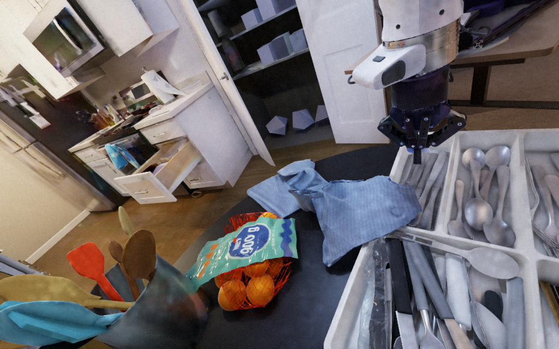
[INFO] camera-nearest of the fork at x=537, y=170 and the spot at pixel x=369, y=18: the fork at x=537, y=170
[INFO] camera-nearest of the knife at x=415, y=222 and the dark handle at x=490, y=304: the dark handle
[INFO] camera-nearest of the spot at pixel x=379, y=54 and the blue towel at x=336, y=203: the spot at pixel x=379, y=54
[INFO] camera-nearest of the spot at pixel x=491, y=126 and the spoon at x=485, y=212: the spoon at x=485, y=212
[INFO] camera-nearest of the spot at pixel x=326, y=288 and the spot at pixel x=500, y=8: the spot at pixel x=326, y=288
